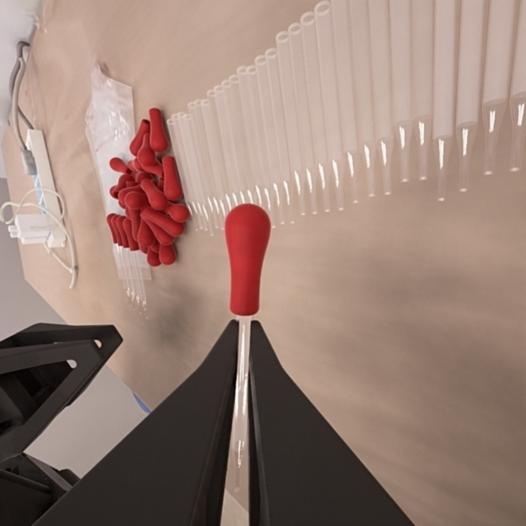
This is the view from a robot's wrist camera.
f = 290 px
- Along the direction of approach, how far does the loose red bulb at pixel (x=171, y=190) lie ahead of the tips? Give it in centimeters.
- I'd say 15.9 cm.
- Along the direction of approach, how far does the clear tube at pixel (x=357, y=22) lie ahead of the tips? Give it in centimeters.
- I'd say 7.8 cm.
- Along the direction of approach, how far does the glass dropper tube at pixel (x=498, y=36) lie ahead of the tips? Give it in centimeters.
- I'd say 3.7 cm.
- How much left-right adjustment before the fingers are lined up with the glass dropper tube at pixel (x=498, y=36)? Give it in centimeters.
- Best guess: 8.4 cm to the right.
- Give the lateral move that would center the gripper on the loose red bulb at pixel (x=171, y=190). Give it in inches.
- Roughly 2.7 in to the left.
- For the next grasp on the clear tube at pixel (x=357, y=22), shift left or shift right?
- The clear tube at pixel (x=357, y=22)? right.
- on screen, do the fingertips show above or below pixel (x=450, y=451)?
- In the picture, the fingertips are above pixel (x=450, y=451).
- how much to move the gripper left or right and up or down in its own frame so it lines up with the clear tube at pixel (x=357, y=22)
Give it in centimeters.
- Move 4.8 cm to the right and 10.4 cm up.
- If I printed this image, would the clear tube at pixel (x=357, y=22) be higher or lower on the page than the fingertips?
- The clear tube at pixel (x=357, y=22) is higher in the image.
